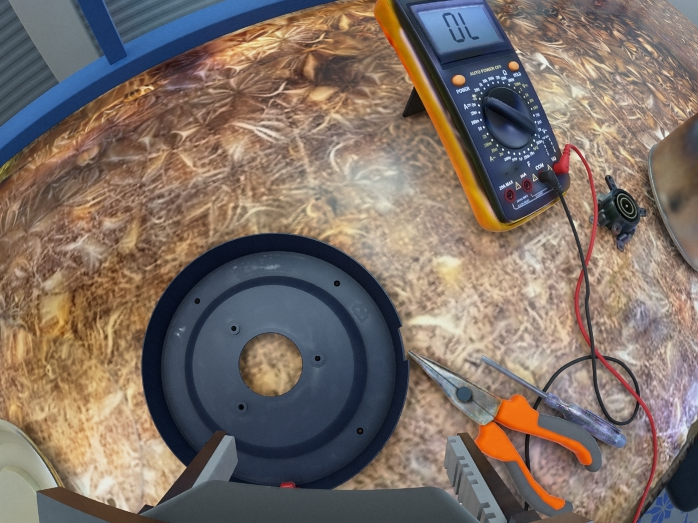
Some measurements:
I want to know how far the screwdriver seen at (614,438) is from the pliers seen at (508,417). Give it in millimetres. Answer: roughly 94 millimetres
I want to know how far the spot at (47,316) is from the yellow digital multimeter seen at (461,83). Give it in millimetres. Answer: roughly 340 millimetres
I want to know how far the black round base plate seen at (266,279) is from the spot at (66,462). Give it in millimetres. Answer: roughly 203 millimetres
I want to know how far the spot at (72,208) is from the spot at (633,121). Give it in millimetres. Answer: roughly 598 millimetres
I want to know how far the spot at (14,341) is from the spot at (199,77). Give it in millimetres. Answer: roughly 293 millimetres
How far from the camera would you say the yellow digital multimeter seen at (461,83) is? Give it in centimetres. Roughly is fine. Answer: roughly 19 centimetres
